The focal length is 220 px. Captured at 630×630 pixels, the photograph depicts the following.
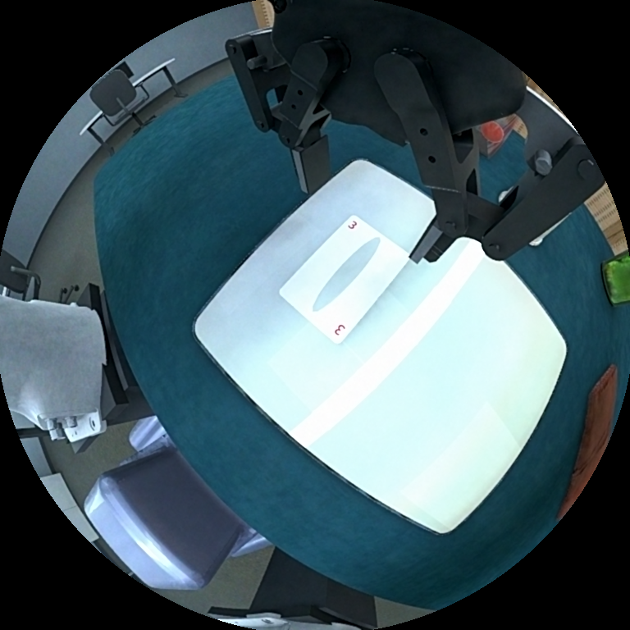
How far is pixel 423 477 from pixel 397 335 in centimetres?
11.3

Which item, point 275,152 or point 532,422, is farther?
point 275,152

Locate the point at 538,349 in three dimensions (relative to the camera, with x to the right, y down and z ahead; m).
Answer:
(0.205, 0.032, 0.126)

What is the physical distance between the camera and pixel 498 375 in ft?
0.422

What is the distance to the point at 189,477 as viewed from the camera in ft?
0.836

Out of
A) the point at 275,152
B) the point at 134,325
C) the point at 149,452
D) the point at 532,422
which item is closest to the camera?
the point at 532,422

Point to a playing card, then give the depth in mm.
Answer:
(335,320), 150 mm

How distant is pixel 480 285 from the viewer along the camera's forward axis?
0.472ft

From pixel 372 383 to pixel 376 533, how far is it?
14.4cm

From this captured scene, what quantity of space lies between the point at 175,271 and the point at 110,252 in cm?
16.1

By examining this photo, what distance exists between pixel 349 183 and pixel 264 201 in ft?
0.263

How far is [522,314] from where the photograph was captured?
134mm

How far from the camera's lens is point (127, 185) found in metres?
0.235

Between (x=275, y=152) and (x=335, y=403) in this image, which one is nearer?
(x=335, y=403)

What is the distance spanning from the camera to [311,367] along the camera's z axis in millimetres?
146

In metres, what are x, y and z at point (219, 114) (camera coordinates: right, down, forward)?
(-0.165, -0.346, 0.243)

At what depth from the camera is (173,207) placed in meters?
0.200

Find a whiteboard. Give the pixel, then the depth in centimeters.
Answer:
(457, 353), 13.7 centimeters

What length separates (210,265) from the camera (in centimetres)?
17.7
